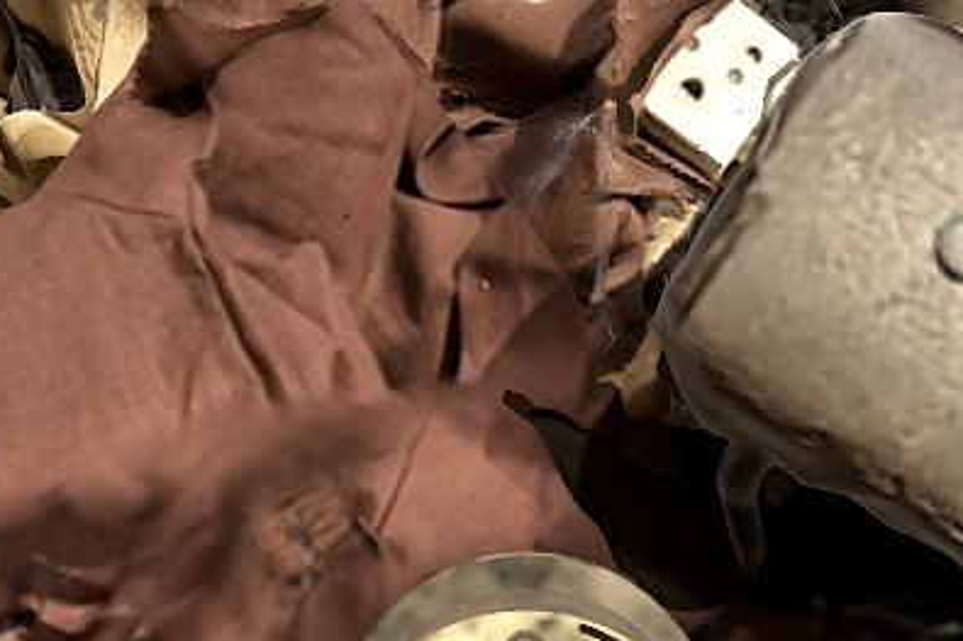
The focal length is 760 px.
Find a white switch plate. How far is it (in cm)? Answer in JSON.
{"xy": [737, 49], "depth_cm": 27.8}
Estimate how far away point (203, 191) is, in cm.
23.9
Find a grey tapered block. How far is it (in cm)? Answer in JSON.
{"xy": [934, 388], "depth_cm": 14.8}
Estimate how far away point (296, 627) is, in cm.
22.7
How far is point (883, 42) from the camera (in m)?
0.152
